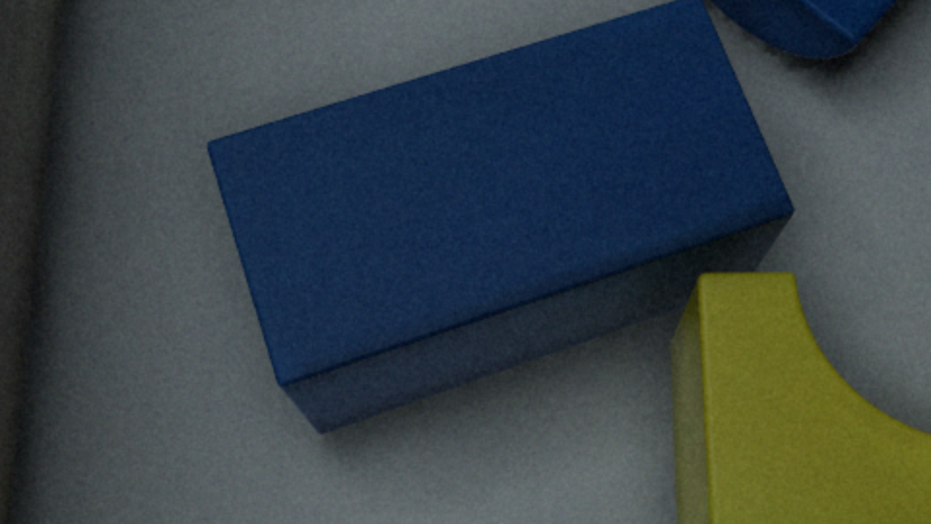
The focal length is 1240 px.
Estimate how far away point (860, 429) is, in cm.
13.4
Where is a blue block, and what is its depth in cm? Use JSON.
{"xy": [369, 297], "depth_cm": 13.3}
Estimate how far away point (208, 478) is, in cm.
15.5
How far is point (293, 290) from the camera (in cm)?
13.2
